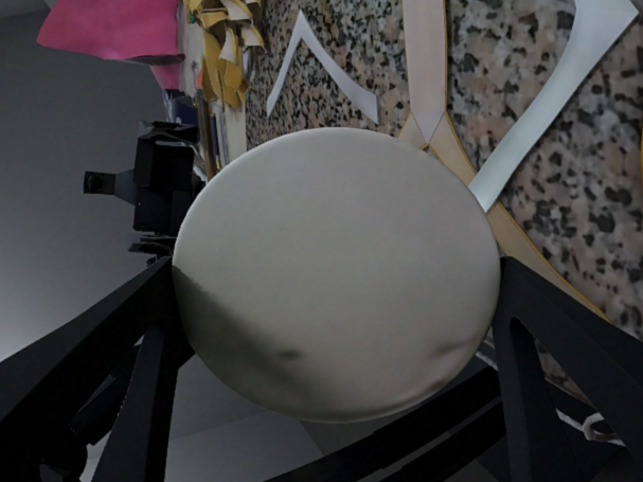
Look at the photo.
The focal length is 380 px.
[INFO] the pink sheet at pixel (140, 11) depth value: 0.825 metres
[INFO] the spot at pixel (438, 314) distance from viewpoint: 0.086 metres
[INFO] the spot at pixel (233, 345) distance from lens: 0.092 metres
